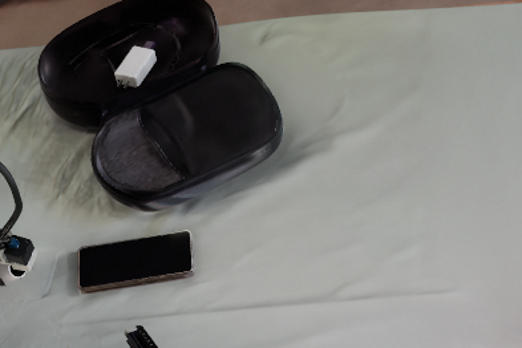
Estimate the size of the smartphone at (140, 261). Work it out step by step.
True size ≈ 16.8 cm
Endpoints: (77, 271), (193, 253)
Apparent size = sqrt((193 - 77)^2 + (271 - 253)^2) = 117 px
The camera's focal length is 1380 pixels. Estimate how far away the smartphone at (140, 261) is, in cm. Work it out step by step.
Depth = focal length * true size / apparent size = 1380 * 16.8 / 117 = 198.2 cm
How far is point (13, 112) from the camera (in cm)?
222.4
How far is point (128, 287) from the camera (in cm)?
193.7
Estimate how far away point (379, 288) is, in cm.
186.5
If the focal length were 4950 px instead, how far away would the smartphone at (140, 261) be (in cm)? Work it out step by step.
Depth = focal length * true size / apparent size = 4950 * 16.8 / 117 = 710.8 cm
